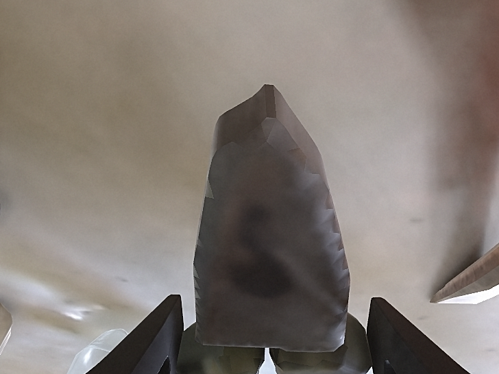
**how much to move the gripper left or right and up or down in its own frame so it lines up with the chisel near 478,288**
right: 9.5 cm / down: 4.3 cm

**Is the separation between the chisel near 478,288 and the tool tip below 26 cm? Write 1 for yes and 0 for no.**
1

